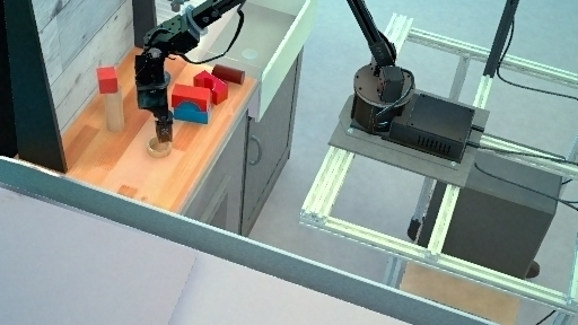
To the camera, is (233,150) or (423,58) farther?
(423,58)

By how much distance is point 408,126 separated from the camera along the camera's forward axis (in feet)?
4.50

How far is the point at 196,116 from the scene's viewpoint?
1.48m

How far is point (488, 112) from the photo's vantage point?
1.47 meters

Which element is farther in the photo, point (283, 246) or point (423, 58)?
point (423, 58)

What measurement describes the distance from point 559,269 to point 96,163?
1.16m

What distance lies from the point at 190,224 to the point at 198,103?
0.39m

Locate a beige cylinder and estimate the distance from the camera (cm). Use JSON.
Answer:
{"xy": [117, 105], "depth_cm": 142.2}

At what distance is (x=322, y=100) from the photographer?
2.37 m

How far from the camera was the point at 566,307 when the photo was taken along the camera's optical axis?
124.8cm

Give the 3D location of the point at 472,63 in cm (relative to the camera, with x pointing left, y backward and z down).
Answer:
(-53.7, -254.2, -28.9)

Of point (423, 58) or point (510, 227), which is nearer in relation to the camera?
point (510, 227)

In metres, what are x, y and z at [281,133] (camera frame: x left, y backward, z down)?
(0.017, -2.017, -0.067)

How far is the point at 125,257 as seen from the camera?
41.97 inches

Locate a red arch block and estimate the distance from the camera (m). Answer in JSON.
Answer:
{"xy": [199, 81], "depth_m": 1.535}

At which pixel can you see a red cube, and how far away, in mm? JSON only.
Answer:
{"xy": [107, 82], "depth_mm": 1384}

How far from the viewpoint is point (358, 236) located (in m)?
1.30

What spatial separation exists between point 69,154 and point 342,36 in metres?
1.32

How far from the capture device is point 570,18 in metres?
2.74

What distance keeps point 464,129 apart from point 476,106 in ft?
0.47

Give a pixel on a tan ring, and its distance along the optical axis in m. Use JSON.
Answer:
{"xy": [157, 155], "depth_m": 1.423}

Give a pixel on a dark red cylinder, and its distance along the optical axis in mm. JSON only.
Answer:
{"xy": [230, 76], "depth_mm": 1557}
